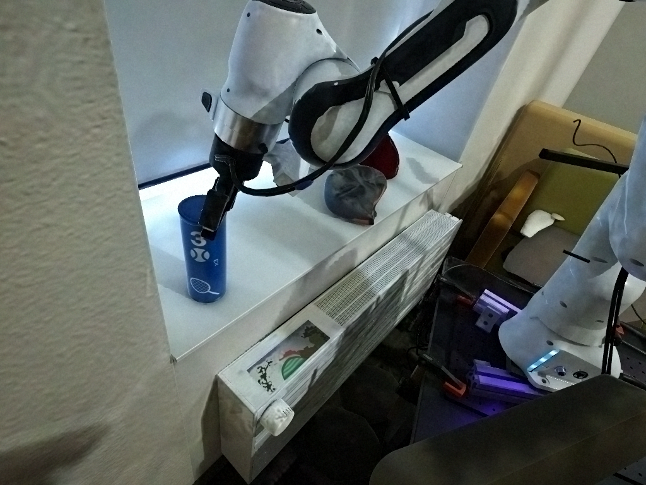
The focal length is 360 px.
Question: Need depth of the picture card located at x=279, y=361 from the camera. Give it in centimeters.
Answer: 83 cm.

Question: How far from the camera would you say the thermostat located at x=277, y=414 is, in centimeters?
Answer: 75 cm.

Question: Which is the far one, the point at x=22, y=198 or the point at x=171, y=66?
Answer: The point at x=171, y=66.

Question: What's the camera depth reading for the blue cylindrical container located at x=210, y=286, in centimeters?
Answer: 68 cm.

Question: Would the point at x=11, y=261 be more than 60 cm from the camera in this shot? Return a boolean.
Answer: False

